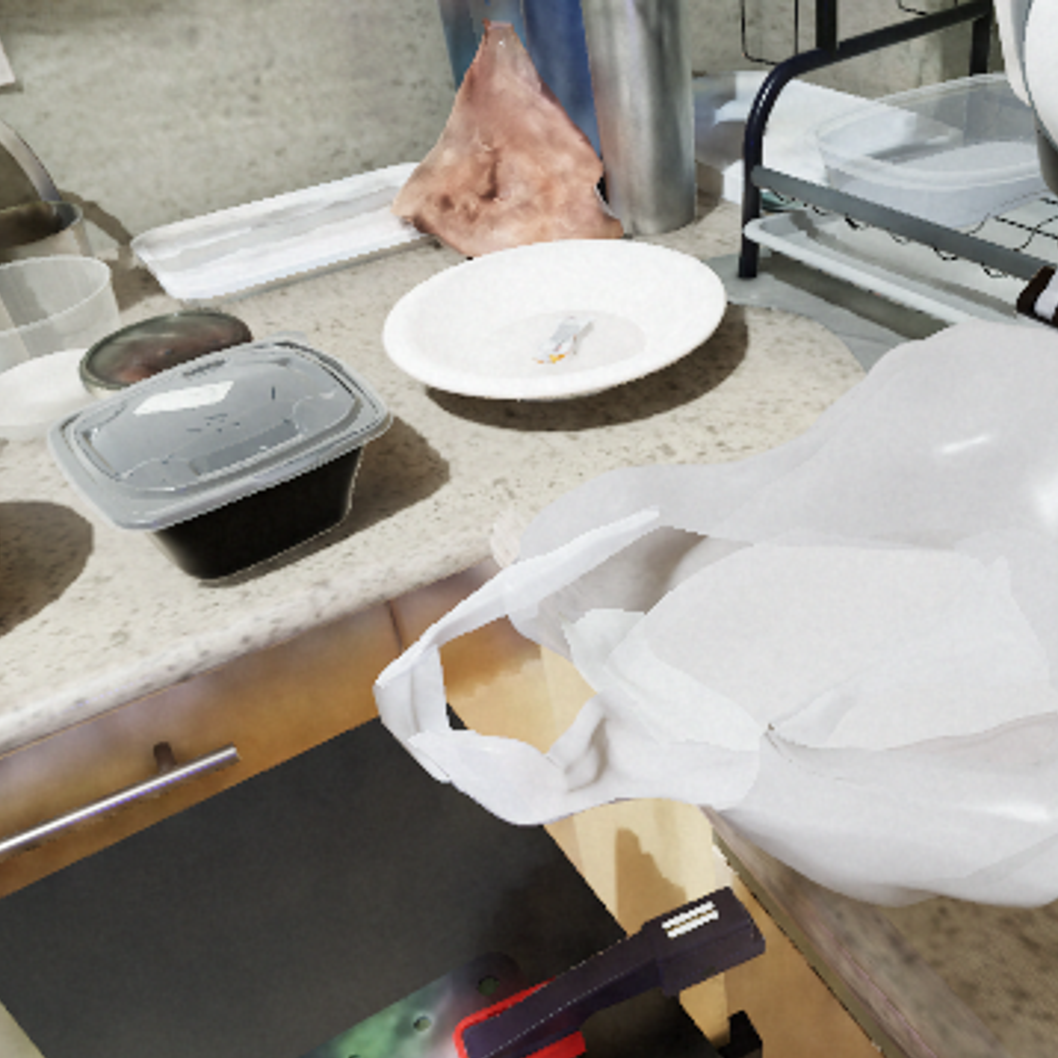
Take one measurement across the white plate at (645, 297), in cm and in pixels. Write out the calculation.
True size ~ 22.3 cm
Edges: (387, 320), (721, 320)
Apparent size = 721 - 387 = 334 px
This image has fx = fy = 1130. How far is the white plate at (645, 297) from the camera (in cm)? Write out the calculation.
Distance = focal length * true size / apparent size = 1130 * 22.3 / 334 = 75.4 cm
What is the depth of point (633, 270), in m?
0.809
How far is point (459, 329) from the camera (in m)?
0.786
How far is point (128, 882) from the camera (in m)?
0.471
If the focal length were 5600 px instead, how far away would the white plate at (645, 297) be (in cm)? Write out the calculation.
Distance = focal length * true size / apparent size = 5600 * 22.3 / 334 = 373.9 cm
